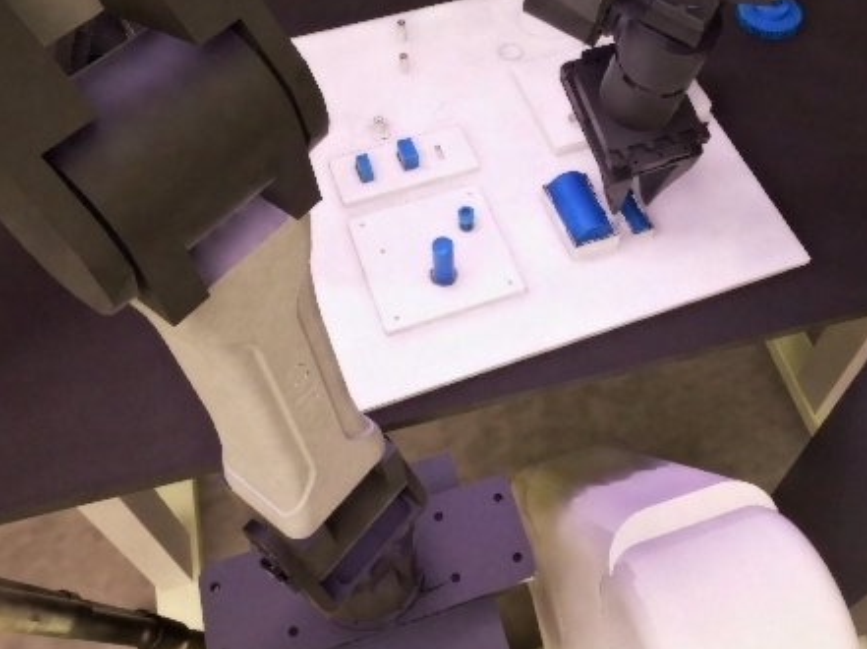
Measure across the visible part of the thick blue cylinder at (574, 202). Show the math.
Real size ≈ 6.1 cm
Endpoints: (560, 175), (595, 239)
Apparent size = √((595 − 560)² + (239 − 175)²) = 73 px
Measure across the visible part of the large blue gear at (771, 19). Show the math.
Real size ≈ 6.3 cm
Endpoints: (739, 25), (802, 14)
Apparent size = √((802 − 739)² + (25 − 14)²) = 64 px
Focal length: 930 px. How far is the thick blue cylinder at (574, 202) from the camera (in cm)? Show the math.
Depth = focal length × real size / apparent size = 930 × 6.1 / 73 = 77.7 cm
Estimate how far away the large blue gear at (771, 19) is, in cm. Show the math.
Depth = focal length × real size / apparent size = 930 × 6.3 / 64 = 91.5 cm
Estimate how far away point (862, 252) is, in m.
0.762
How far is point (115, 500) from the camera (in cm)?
116.2
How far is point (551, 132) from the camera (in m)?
0.796
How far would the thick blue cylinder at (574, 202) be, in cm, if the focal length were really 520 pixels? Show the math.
Depth = focal length × real size / apparent size = 520 × 6.1 / 73 = 43.5 cm
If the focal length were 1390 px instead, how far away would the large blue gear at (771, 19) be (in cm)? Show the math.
Depth = focal length × real size / apparent size = 1390 × 6.3 / 64 = 136.8 cm
